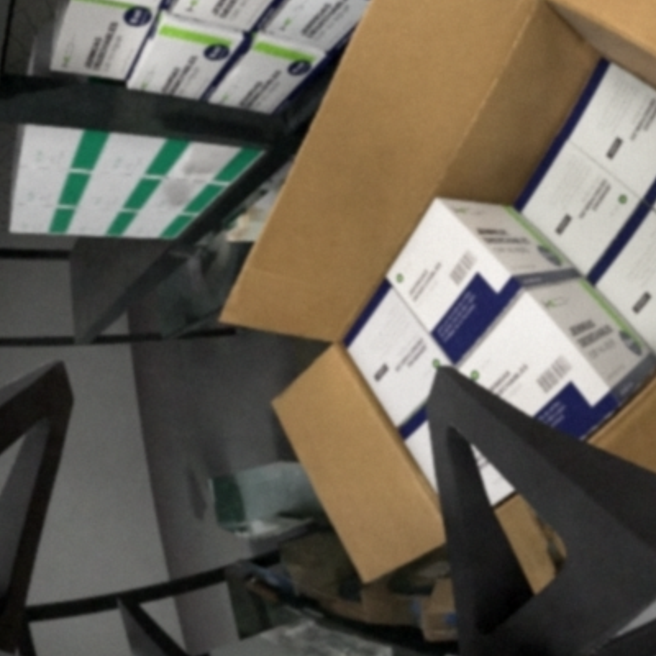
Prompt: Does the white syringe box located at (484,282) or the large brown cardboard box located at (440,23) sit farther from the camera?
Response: The white syringe box

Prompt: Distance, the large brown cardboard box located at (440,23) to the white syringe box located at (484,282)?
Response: Roughly 32.0 centimeters

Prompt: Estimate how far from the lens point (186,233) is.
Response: Roughly 126.6 centimeters

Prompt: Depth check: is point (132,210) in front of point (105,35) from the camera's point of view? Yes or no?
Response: No

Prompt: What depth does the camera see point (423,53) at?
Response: Roughly 47.8 centimeters

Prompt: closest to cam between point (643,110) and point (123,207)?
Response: Point (643,110)

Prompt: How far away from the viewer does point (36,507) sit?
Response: Roughly 8.9 centimeters

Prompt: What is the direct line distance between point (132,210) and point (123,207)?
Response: Roughly 3.2 centimeters

